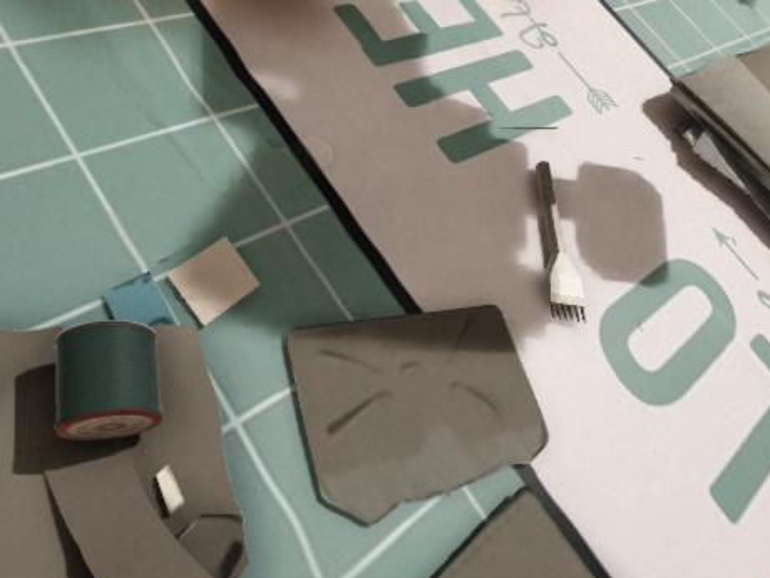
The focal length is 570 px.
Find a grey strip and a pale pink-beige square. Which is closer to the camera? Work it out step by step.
Grey strip: pixel (129, 555), depth ≈ 14.4 cm
Pale pink-beige square: pixel (206, 287), depth ≈ 19.7 cm
Depths: 14.4 < 19.7
Closer to the camera: grey strip
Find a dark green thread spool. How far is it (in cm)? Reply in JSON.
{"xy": [119, 352], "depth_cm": 14.9}
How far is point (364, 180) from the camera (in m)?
0.247
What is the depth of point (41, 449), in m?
0.156
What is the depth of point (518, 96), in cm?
31.3
